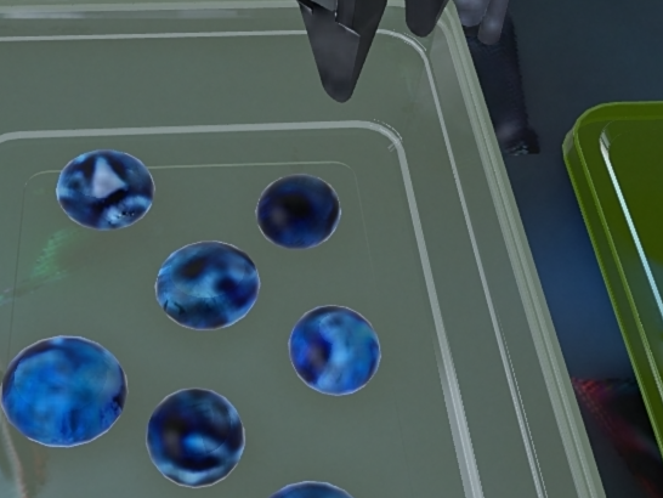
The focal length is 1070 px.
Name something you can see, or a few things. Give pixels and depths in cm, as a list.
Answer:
- dark blue ball (311, 204): 30.9 cm

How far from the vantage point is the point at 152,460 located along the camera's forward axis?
263mm

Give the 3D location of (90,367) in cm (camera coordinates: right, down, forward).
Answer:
(-6.1, 3.0, 26.9)

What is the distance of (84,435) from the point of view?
0.264m

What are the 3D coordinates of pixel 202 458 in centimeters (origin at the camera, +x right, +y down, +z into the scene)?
(-3.1, 5.0, 25.7)

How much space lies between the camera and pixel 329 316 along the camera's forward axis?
283 mm

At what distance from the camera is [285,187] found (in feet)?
1.023

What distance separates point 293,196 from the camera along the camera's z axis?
31.0 centimetres

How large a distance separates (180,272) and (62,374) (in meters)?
0.044

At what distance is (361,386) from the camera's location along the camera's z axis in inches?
11.15

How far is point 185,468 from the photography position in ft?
0.844

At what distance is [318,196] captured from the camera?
0.311m
